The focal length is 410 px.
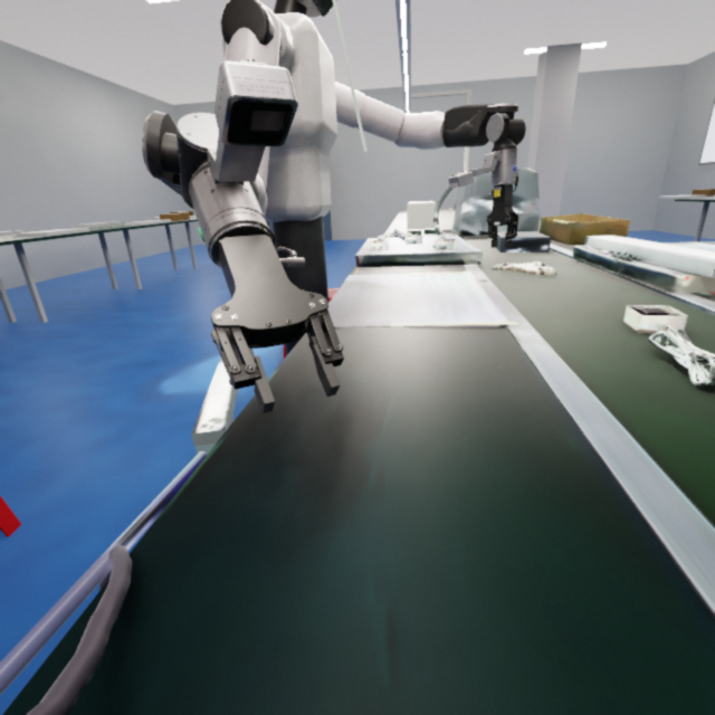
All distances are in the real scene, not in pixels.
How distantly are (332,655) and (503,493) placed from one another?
0.154 meters

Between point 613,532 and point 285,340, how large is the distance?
254mm

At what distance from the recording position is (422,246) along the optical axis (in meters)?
1.308

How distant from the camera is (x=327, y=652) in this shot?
0.617 ft

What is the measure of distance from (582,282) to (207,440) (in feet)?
2.869

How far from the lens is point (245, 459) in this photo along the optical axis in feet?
1.088

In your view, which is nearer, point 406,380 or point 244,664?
point 244,664

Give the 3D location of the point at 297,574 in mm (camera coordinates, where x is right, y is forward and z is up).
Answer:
(-34, 228, -122)

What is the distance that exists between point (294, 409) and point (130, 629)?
22.7cm

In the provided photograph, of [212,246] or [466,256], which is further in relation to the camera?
[466,256]

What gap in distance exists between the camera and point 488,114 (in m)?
0.985

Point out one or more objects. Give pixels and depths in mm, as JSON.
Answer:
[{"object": "white tray", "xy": [369, 259], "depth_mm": 1180}, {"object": "metal rail", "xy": [625, 455], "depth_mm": 313}, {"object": "whitish-grey sheet", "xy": [457, 297], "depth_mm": 805}]

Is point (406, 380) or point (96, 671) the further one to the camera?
point (406, 380)

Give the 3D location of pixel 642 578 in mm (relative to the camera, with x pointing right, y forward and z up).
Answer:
(152, 217, -118)

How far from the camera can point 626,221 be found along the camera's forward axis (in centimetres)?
139.6

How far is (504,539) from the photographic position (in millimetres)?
245

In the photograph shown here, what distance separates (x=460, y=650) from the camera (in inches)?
7.34

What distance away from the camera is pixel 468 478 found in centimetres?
29.8
